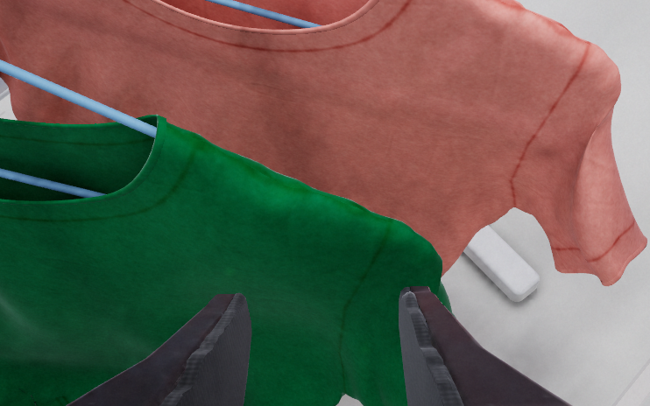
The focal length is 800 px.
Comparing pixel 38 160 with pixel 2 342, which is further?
pixel 2 342

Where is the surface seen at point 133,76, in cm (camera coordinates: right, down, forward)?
(-11.8, -7.8, 50.4)

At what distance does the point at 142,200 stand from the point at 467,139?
0.194 meters

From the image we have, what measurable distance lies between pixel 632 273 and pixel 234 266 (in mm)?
426

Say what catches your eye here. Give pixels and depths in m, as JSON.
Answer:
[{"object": "blue hanger", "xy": [107, 113], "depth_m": 0.297}]

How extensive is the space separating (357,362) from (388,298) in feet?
0.244

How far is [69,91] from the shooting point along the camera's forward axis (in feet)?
0.966

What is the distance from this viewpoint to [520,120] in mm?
408

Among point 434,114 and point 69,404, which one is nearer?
point 69,404

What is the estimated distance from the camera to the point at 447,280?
0.672 meters

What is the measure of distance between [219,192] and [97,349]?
279 millimetres

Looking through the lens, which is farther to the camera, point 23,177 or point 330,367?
point 330,367

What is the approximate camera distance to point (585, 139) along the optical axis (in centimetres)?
40.2

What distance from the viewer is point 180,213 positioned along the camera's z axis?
334 mm

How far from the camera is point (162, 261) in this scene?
1.255ft

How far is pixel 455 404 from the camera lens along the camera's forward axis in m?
0.088

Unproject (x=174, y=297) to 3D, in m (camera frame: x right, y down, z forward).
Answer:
(-0.079, 0.050, 0.425)

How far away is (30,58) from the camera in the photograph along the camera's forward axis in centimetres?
51.3
